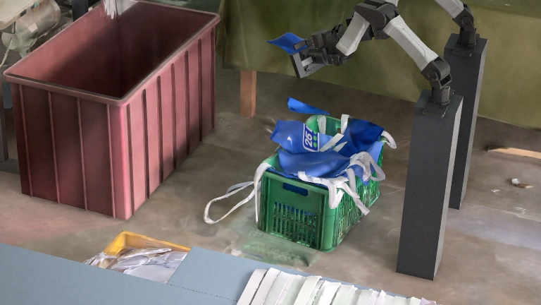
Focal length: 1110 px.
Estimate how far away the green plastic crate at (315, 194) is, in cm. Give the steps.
Physical size ≈ 39.1 cm
Opposite edges: (260, 202), (354, 225)
Size in pixels = √((354 − 260)² + (225 − 202)²) = 97 px
Depth = focal length × physical size / size in pixels = 1110 × 39.1 / 97 = 447.4 cm
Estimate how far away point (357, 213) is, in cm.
436.3
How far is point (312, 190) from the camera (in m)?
4.063
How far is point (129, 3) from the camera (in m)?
4.818
